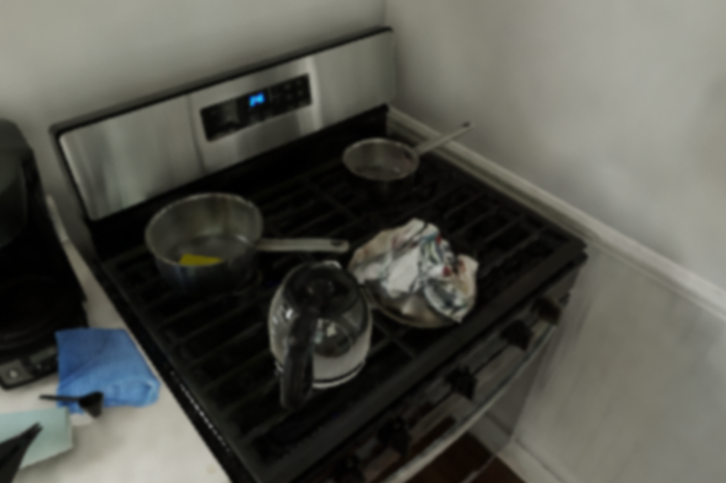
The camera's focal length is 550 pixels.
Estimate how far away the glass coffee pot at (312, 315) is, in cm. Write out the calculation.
True size ≈ 17.8 cm
Edges: (308, 263), (330, 386)
Apparent size = √((330 − 308)² + (386 − 263)²) = 125 px
Depth = focal length × true size / apparent size = 550 × 17.8 / 125 = 78.3 cm
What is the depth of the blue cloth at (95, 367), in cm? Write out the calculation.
True size ≈ 13.4 cm
Edges: (59, 367), (149, 367)
Apparent size = 149 − 59 = 90 px
Depth = focal length × true size / apparent size = 550 × 13.4 / 90 = 81.9 cm
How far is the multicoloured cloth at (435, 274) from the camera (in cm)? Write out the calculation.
True size ≈ 19.8 cm
Edges: (369, 241), (473, 293)
Apparent size = √((473 − 369)² + (293 − 241)²) = 116 px
Depth = focal length × true size / apparent size = 550 × 19.8 / 116 = 93.9 cm
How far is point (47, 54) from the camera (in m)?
0.935
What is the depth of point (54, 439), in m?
0.730
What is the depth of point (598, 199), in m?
1.114
